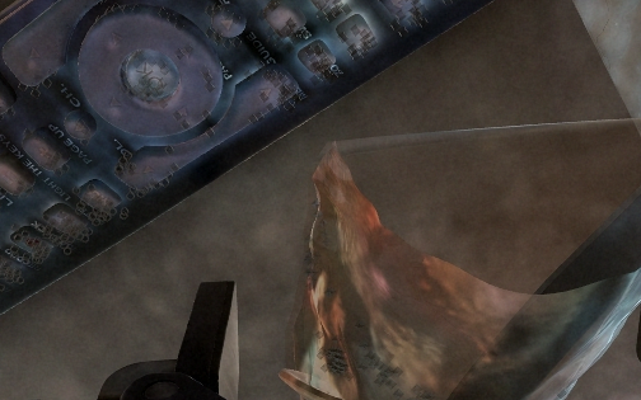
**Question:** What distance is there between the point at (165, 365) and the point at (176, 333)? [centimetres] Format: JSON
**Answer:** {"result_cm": 7.6}

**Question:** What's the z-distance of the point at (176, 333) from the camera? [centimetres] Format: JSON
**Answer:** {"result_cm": 20.2}

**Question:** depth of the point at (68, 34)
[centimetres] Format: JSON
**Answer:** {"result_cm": 13.1}

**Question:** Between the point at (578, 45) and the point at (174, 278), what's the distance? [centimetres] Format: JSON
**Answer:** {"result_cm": 11.1}

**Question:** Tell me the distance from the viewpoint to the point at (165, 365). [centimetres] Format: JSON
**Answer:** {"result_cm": 12.7}

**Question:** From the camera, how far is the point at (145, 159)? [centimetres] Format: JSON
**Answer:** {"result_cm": 14.4}

